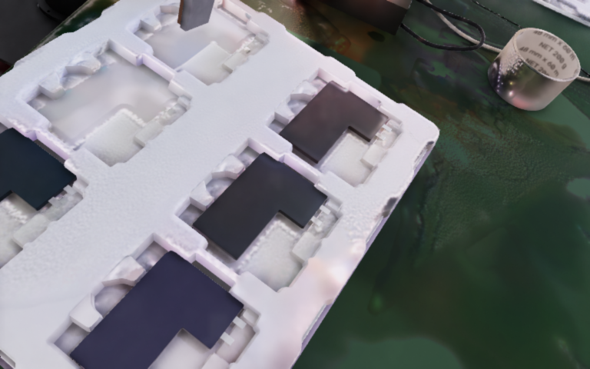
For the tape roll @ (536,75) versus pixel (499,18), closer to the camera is the tape roll @ (536,75).
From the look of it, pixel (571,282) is 0.460 m from the camera.
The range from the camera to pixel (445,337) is 0.403 m.
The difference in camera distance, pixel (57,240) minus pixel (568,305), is -0.175 m.
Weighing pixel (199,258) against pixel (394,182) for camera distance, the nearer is pixel (199,258).
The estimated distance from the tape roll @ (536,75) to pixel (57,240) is 0.524 m.
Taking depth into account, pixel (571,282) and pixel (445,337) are 0.161 m apart.
